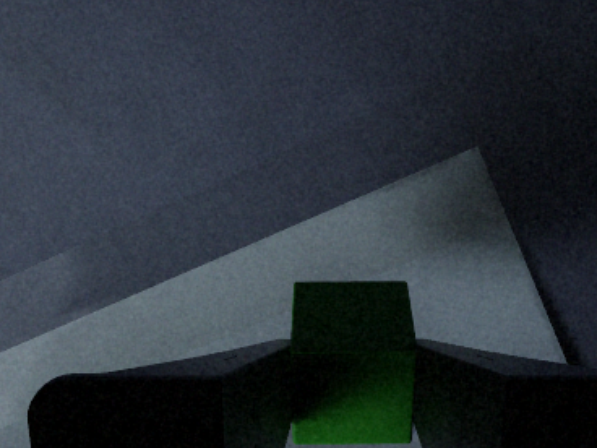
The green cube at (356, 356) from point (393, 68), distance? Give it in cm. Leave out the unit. 7.4
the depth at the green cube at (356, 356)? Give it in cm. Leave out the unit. 17.0
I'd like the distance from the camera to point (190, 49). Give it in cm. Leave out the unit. 20.2
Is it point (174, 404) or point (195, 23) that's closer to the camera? point (174, 404)
